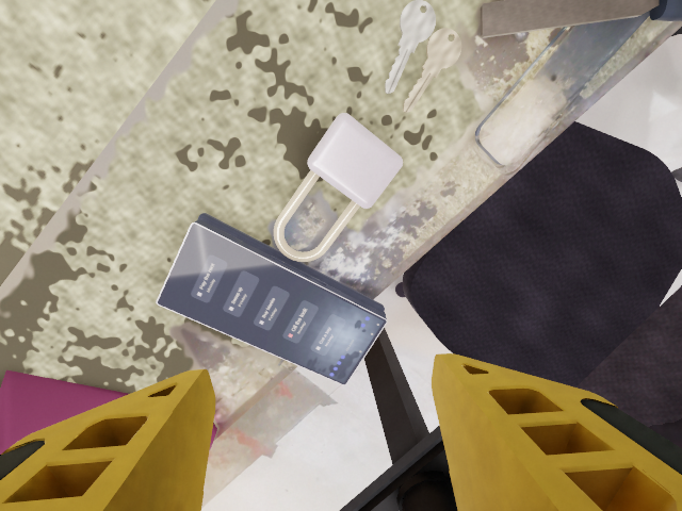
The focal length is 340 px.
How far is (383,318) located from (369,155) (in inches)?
5.13

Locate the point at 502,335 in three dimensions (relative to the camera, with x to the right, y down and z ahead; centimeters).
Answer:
(38.7, 19.3, 81.6)

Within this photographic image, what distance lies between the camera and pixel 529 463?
0.166 feet

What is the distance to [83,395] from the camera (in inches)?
11.53

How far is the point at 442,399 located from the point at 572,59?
0.28 meters

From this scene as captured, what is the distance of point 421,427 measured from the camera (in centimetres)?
44.1

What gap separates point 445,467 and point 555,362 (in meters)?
0.66

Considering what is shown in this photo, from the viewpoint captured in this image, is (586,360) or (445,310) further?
(586,360)

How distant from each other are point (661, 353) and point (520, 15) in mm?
932

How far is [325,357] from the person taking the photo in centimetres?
28.8

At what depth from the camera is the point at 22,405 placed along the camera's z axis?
27.8 cm

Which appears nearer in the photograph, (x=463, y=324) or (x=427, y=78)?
(x=427, y=78)

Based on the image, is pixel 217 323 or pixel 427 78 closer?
pixel 427 78

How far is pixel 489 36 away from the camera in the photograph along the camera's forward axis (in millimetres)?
240

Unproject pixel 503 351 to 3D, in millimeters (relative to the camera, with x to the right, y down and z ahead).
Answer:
(397, 236, 832)

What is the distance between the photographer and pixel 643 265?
0.79 meters

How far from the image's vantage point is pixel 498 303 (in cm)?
78.7
